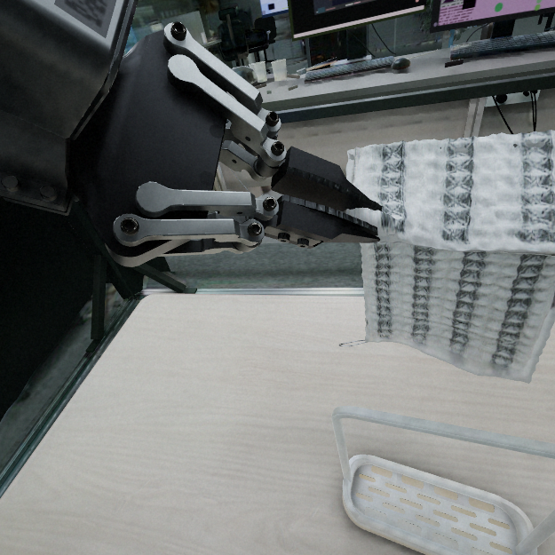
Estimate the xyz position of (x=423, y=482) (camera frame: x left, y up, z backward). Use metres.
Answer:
(-0.151, -0.212, -0.333)

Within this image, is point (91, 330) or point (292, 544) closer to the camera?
point (292, 544)

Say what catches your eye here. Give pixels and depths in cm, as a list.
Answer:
- small white towel rack (454, 518): 30.7 cm

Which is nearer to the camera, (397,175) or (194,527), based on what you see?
(397,175)

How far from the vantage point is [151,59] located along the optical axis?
12.0cm

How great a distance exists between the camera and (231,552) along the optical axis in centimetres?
32.8

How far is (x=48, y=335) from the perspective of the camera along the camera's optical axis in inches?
55.36

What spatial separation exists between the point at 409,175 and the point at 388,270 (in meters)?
0.099

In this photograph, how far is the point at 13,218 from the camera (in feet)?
4.166

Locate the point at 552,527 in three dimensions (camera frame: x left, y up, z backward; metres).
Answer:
(-0.200, -0.181, -0.234)

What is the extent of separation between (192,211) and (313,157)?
2.48 inches

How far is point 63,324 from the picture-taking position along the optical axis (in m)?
1.467

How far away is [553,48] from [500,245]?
1671 mm

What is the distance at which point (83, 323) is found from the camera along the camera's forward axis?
162.4 cm

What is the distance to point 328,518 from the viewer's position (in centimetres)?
33.5

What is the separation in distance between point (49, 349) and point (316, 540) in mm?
1505

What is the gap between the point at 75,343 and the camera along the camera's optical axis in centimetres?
152.6
